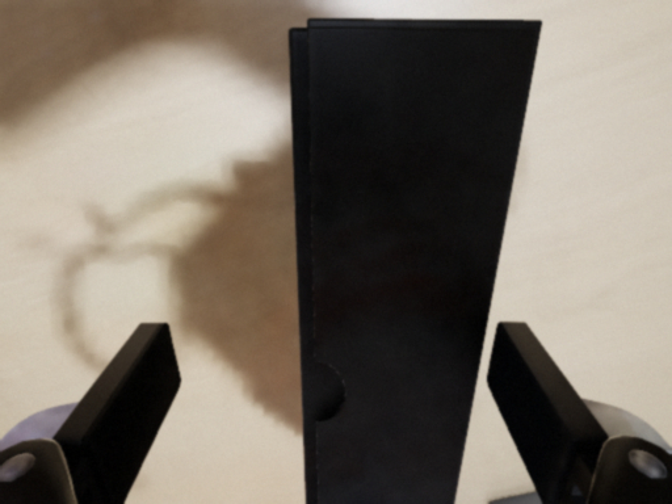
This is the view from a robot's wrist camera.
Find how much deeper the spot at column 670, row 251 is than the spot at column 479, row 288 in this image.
149 mm.

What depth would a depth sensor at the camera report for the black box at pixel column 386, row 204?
94 mm.

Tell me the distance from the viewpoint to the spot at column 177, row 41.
212 mm.

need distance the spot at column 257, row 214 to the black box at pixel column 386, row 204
167 mm.

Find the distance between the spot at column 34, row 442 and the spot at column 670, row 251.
320 mm.

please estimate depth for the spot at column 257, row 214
249 mm.

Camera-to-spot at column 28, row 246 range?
263 mm.

